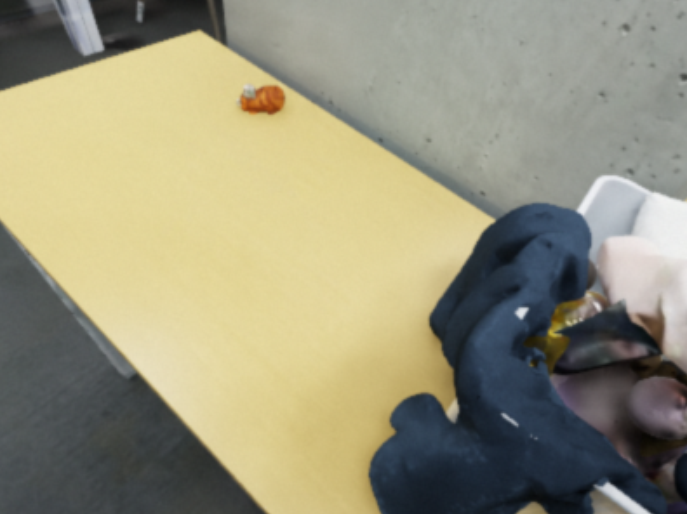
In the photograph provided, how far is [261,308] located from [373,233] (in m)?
0.175

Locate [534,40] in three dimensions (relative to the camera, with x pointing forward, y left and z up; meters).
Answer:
(0.441, -0.199, 0.225)

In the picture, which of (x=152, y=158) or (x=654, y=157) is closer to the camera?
(x=654, y=157)

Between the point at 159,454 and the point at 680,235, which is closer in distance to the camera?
the point at 680,235

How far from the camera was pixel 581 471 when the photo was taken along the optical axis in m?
0.222

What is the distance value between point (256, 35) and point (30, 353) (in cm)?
102.3

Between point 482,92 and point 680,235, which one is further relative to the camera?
point 482,92

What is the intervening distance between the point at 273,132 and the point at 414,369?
407 millimetres

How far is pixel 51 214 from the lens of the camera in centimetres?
48.5

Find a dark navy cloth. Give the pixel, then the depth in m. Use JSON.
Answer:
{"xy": [543, 254], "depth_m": 0.317}

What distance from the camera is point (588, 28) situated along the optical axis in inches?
15.93

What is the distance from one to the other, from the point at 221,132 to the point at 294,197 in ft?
0.538

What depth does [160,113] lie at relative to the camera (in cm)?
62.4

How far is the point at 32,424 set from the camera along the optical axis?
101.4 centimetres

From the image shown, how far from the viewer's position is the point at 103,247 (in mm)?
467

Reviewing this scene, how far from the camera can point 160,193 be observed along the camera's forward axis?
527 millimetres

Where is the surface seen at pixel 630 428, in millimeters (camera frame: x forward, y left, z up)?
(351, -246, -147)

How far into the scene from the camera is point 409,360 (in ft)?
1.413
